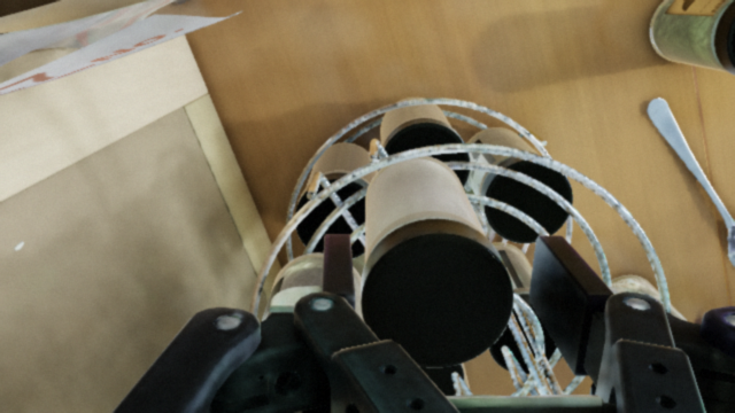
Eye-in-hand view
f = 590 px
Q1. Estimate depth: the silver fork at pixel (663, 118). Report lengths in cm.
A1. 38.9

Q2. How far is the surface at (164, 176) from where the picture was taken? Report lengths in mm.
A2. 301

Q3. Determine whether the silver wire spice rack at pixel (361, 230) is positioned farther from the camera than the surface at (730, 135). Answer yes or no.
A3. No.

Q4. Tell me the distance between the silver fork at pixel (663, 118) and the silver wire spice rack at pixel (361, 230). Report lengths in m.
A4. 0.243

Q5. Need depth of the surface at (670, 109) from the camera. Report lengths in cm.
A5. 38.7

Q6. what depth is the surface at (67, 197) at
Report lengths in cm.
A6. 22.4

